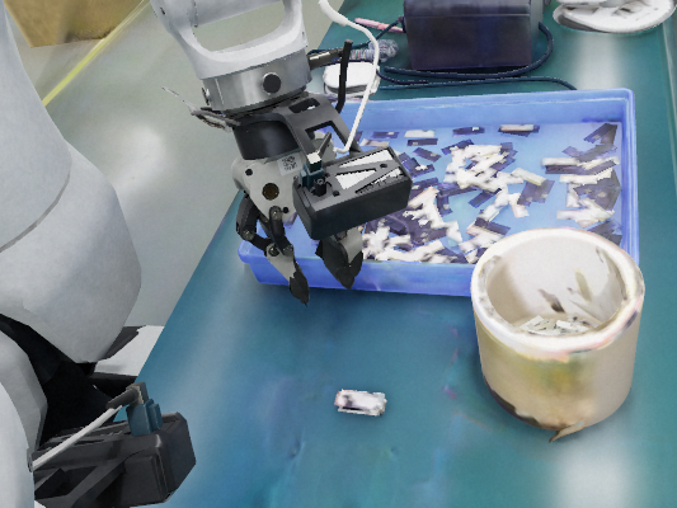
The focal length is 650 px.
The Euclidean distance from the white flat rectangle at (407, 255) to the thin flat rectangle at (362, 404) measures 6.2 in.
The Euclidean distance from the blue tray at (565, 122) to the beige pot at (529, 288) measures 10.4 in.
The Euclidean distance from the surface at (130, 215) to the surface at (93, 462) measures 78.6 in.
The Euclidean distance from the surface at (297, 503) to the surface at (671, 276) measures 13.4 in.
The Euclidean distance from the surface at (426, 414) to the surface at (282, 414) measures 4.5 in.
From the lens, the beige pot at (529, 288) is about 19.1 in away.
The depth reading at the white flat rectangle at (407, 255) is 23.3 in.
